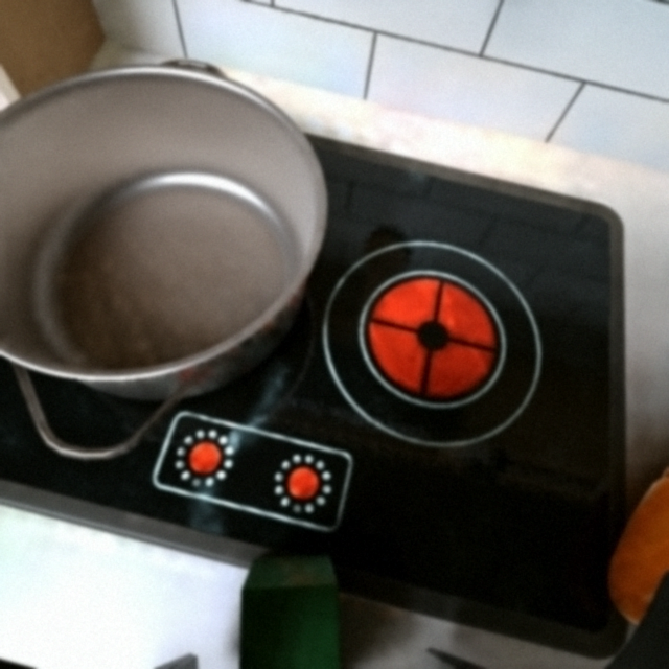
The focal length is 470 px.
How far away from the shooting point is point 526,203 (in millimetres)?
228

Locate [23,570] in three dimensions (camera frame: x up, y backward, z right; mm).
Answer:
(-79, -157, -104)

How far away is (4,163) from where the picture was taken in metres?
0.165

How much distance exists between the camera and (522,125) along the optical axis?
24.4cm

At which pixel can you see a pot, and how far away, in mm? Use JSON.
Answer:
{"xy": [127, 185], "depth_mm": 210}

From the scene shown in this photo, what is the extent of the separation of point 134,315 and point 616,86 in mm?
236

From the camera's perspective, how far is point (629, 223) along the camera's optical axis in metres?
0.233

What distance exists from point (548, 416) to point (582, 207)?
0.361 feet

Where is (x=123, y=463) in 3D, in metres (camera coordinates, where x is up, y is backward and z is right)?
(-0.046, -0.169, -0.076)

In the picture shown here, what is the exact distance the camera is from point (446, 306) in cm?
20.3

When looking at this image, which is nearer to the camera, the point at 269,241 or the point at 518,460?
the point at 518,460

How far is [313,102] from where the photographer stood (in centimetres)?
24.9

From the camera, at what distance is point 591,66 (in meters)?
0.210

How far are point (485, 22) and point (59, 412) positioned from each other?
0.775ft

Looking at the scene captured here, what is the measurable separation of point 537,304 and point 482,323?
2.8cm

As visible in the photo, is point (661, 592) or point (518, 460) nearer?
point (661, 592)

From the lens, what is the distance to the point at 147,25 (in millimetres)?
242

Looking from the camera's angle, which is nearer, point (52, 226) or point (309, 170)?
point (309, 170)
